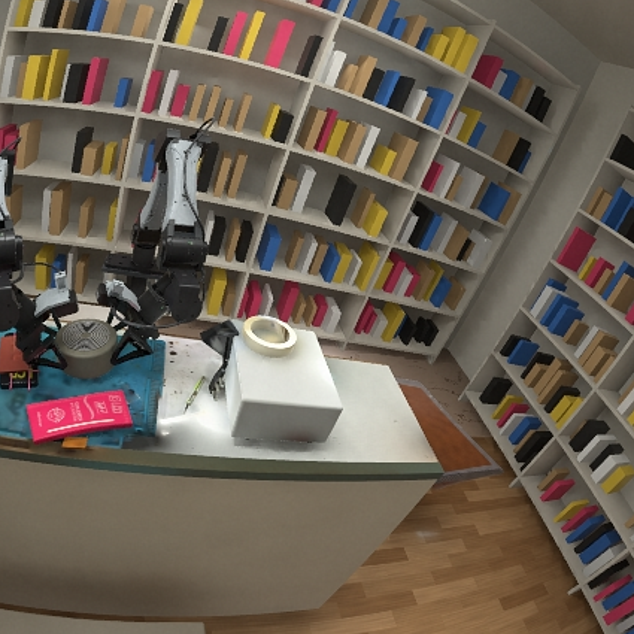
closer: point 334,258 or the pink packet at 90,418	The pink packet at 90,418
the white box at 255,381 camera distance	0.71 m
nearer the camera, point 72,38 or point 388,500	Point 388,500
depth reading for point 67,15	1.31 m
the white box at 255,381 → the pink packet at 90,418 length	0.29 m
